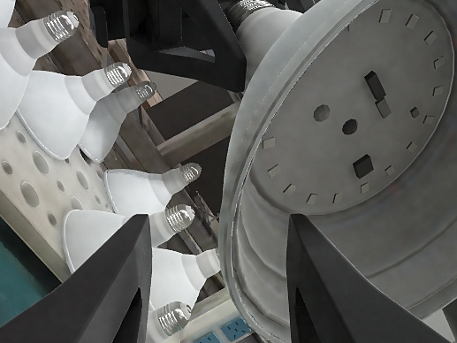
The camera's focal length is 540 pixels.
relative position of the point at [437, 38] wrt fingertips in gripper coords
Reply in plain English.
The arm brings its fingertips to the point at [437, 38] by translating the gripper 0.066 m right, 0.019 m up and 0.064 m forward.

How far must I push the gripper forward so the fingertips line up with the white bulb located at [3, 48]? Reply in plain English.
The fingertips would draw level with the white bulb located at [3, 48] after a forward move of 0.380 m.

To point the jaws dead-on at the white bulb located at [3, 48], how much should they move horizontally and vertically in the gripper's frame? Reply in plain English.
In the gripper frame, pointing the fingers straight at the white bulb located at [3, 48] calls for a shift of 0.206 m left and 0.109 m down.

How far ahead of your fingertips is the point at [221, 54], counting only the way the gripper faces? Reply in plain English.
The fingertips would draw level with the point at [221, 54] after a forward move of 0.094 m.

